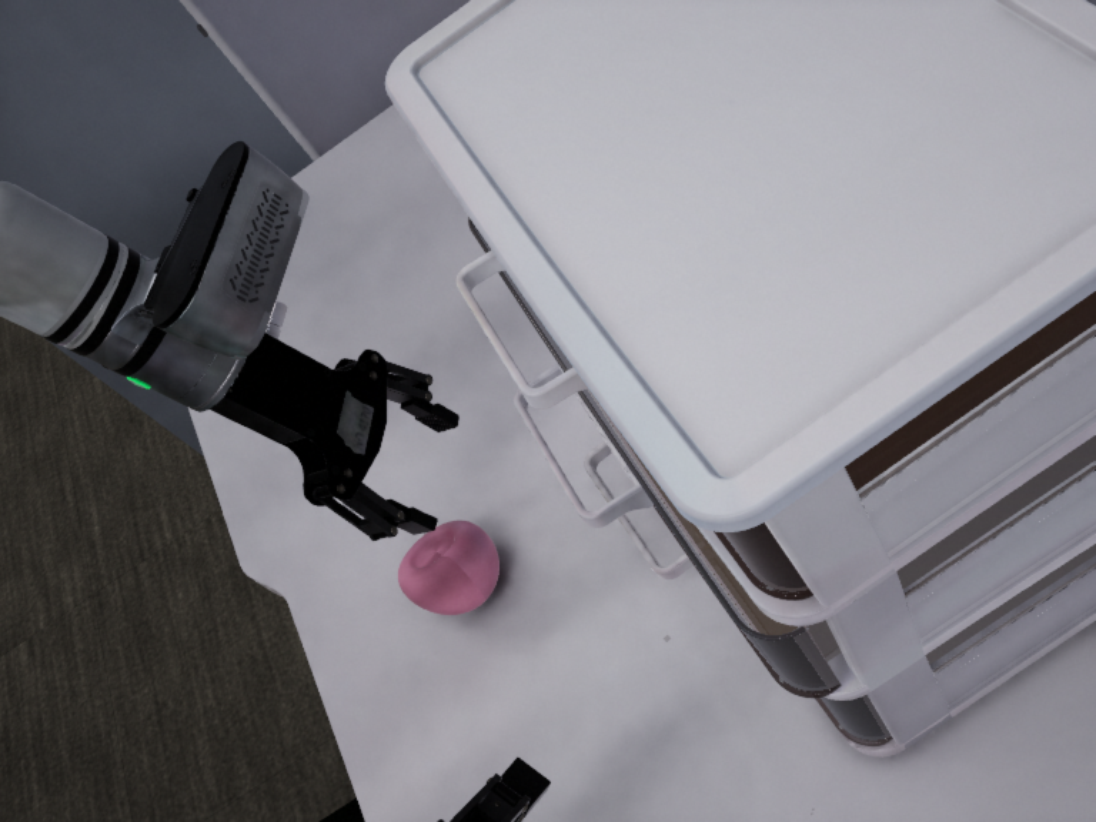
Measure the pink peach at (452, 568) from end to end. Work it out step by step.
True size ≈ 6.3 cm
Edges: (417, 604), (487, 534)
Size in pixels = √((487 - 417)² + (604 - 534)²) = 99 px
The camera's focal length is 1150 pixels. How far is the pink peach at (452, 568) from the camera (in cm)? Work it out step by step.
Distance = focal length × true size / size in pixels = 1150 × 6.3 / 99 = 73.2 cm
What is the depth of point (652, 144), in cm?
49.7
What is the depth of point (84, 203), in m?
1.12
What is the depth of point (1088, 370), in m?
0.42
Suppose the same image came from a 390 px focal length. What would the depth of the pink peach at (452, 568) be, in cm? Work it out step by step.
Distance = focal length × true size / size in pixels = 390 × 6.3 / 99 = 24.8 cm
